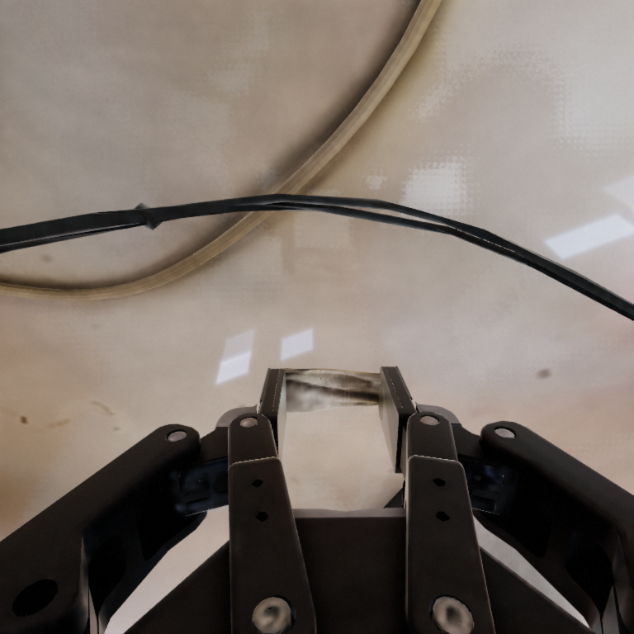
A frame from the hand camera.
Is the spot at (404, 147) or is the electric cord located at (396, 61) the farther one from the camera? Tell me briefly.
Probably the spot at (404, 147).

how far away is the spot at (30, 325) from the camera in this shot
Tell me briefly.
19.5 cm.

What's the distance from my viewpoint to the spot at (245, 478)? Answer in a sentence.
It's roughly 8.1 cm from the lens.

